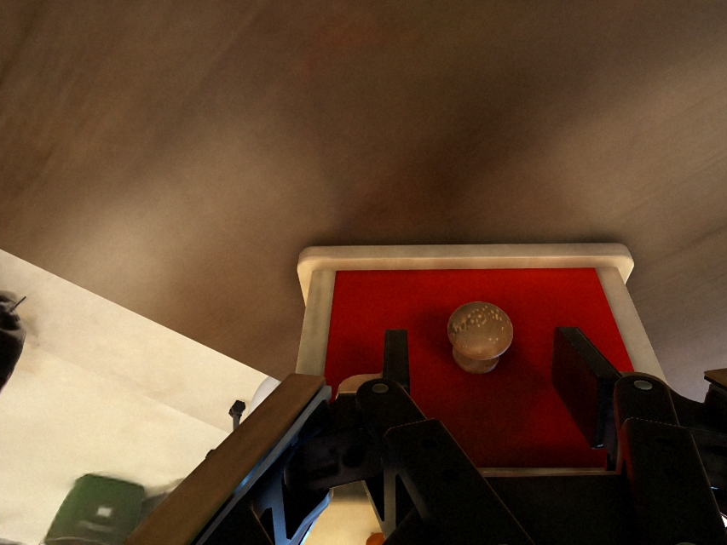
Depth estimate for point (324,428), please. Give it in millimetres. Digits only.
115
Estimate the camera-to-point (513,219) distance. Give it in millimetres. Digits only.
204
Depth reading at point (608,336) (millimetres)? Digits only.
184
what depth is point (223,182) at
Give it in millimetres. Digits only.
198
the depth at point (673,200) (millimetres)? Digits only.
192
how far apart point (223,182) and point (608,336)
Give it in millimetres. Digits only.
162
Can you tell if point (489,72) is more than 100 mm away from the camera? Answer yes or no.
Yes
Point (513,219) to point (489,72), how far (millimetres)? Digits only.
66
